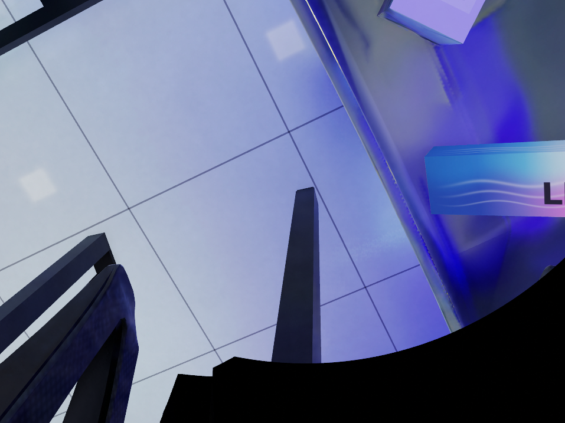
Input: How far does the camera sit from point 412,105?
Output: 62 cm
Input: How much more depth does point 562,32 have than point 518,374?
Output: 56 cm
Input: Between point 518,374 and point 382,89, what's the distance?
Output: 63 cm
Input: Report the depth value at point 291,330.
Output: 55 cm
